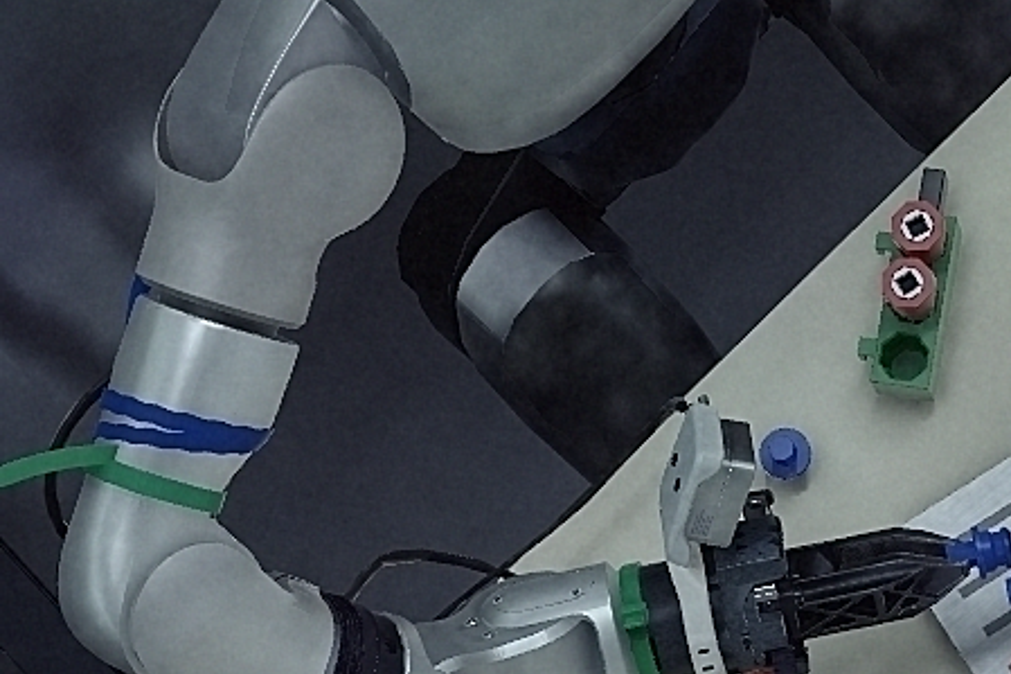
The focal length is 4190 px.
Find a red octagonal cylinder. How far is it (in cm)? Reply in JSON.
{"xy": [908, 231], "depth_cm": 180.9}
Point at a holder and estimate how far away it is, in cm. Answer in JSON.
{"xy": [901, 368], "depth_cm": 185.3}
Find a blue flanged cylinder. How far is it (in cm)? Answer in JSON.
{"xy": [987, 557], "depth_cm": 173.9}
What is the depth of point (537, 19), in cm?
162.2
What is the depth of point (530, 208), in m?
2.00
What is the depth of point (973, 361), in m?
1.85
